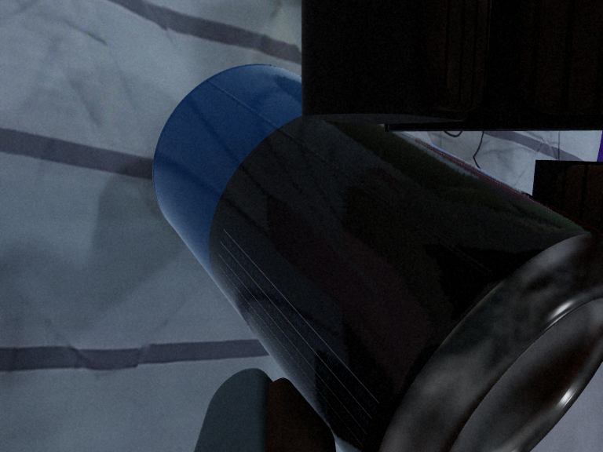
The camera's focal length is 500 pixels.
Query: How far is the spot at <519, 13> from where the picture was taken? Reply in plain English.
Result: Looks like 62 millimetres.
Query: How far is the spot at <225, 256> from where the picture was taken? Reply in plain English.
Result: Looks like 120 millimetres.
Query: How far is the spot at <550, 224> from where the picture was taken? Reply in plain English.
Result: Looks like 85 millimetres.
